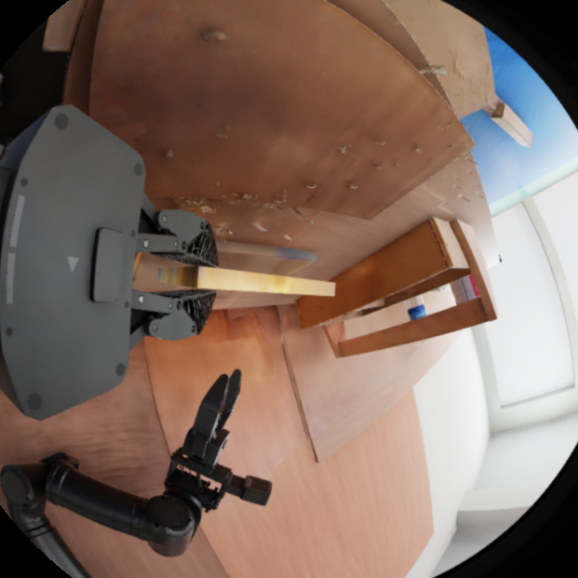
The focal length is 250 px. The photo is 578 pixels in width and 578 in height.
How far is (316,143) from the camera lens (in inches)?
6.16

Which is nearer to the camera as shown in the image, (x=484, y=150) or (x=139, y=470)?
(x=139, y=470)

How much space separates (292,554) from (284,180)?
0.94m

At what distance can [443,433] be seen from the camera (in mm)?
1341

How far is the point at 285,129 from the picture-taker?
13.8 centimetres

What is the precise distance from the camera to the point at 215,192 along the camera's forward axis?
0.18 metres

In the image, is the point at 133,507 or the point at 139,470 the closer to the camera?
the point at 133,507

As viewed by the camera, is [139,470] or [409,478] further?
[409,478]

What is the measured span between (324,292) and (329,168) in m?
0.13

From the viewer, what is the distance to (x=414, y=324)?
536 millimetres

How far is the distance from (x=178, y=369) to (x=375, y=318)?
2.934 ft

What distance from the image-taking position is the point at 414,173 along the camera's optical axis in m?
0.21

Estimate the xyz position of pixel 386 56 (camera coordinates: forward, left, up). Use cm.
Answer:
(8.8, -5.4, 12.8)

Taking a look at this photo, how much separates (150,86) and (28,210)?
96 mm

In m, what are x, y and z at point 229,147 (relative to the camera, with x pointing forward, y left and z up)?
(0.141, 0.039, 0.091)

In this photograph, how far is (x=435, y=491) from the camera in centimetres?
107.2

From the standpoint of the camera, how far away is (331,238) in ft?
1.22

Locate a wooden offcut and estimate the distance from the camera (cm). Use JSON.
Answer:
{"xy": [277, 284], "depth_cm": 21.8}

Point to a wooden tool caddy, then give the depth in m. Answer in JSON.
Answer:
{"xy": [405, 262], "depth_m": 0.423}
